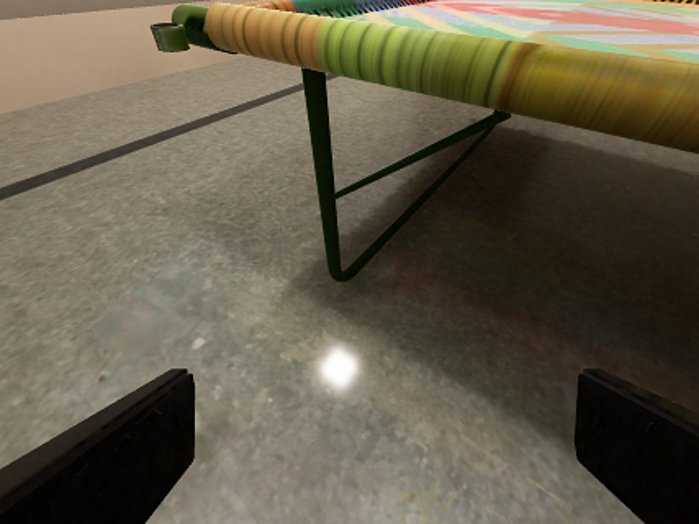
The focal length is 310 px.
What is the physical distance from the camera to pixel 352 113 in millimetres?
1405

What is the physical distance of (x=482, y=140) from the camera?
1176mm

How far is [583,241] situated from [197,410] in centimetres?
95.8

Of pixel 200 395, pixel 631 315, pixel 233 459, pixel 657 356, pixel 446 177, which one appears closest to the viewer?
pixel 233 459

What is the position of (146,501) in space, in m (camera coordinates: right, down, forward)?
(-0.039, 0.046, 0.059)

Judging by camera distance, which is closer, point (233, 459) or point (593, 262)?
point (233, 459)

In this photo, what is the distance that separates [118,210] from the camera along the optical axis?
872 mm

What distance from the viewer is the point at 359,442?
18.40 inches

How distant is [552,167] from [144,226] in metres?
1.307

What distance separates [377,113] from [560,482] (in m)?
1.406

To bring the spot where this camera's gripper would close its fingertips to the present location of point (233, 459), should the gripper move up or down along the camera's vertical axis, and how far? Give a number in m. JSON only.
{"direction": "down", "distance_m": 0.249}

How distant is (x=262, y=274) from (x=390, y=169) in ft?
1.443

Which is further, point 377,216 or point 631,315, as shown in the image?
point 377,216

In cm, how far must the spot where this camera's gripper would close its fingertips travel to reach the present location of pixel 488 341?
58.6

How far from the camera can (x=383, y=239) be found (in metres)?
0.758

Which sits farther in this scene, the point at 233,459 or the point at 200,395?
the point at 200,395

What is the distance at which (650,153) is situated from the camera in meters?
1.166

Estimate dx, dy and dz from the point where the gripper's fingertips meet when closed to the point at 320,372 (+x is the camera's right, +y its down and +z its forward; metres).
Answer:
(-0.061, 0.156, 0.468)

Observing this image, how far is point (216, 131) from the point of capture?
1.247 m

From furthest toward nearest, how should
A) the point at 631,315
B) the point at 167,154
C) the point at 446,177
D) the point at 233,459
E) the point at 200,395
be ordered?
the point at 167,154 > the point at 446,177 > the point at 631,315 > the point at 200,395 > the point at 233,459

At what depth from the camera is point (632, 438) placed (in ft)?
0.197

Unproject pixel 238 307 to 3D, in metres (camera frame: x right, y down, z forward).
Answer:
(-0.231, 0.092, 0.643)

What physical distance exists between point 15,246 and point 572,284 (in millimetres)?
1328

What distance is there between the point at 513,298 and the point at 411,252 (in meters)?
0.247

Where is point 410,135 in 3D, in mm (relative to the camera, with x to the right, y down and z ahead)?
(249, -521, 1251)

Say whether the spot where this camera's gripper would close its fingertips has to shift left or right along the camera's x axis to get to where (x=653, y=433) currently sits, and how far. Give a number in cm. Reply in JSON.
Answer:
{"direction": "right", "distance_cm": 4.7}

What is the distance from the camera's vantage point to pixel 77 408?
1.645 feet
